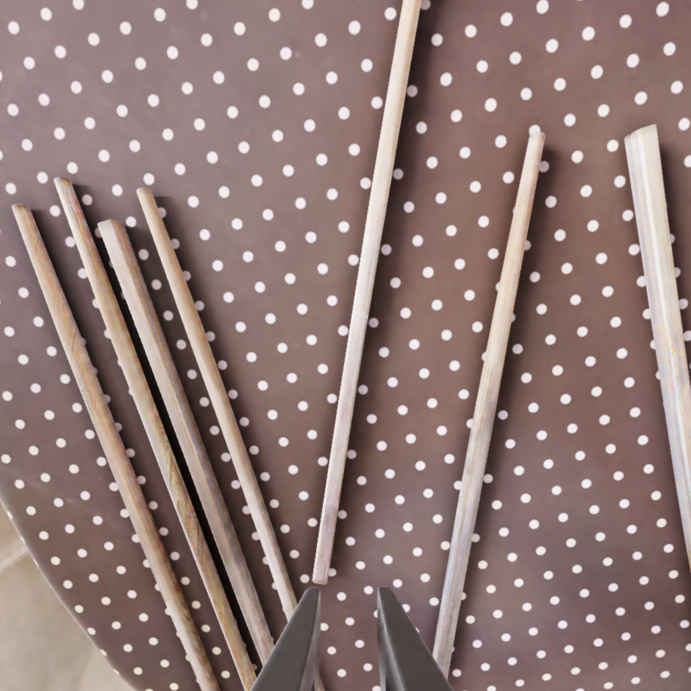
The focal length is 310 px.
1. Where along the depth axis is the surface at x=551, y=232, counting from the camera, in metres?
0.111 metres.
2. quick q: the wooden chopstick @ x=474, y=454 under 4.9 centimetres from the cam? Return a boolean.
False
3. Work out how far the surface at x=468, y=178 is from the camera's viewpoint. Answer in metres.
0.110 metres.
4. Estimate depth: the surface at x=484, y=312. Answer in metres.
0.115 metres.
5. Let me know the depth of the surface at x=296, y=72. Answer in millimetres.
106 millimetres.
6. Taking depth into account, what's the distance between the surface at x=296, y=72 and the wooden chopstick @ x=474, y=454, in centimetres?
14.9 centimetres.
